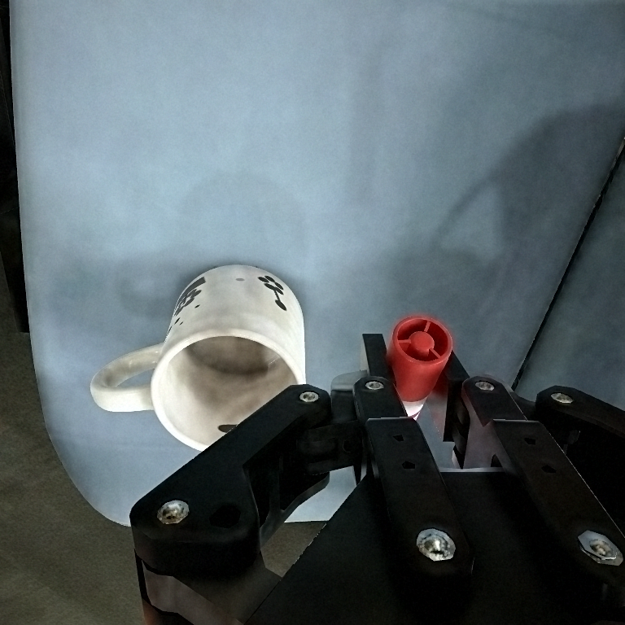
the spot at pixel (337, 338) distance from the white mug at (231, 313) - 13 centimeters
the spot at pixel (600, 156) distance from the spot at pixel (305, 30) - 22 centimeters
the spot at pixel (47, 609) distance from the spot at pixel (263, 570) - 179 centimeters
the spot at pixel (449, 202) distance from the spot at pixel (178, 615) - 30 centimeters
